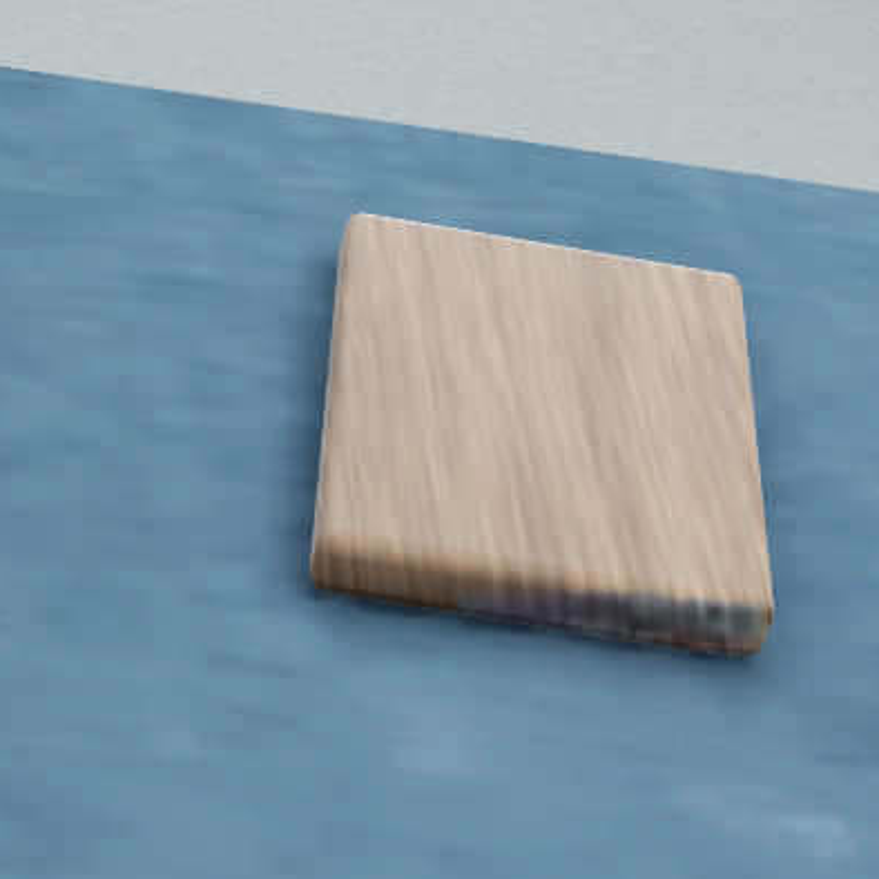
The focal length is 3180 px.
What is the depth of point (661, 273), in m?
0.586
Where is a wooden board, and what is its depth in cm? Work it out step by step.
Position in the image: (556, 384)
Endpoints: (325, 399), (758, 469)
Apparent span = sqrt((758 - 325)^2 + (469 - 399)^2) = 439 px
True span: about 7.3 cm
Distance = focal length * true span / apparent span = 3180 * 7.3 / 439 = 52.9 cm
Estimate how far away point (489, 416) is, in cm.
52.4
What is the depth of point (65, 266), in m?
0.553
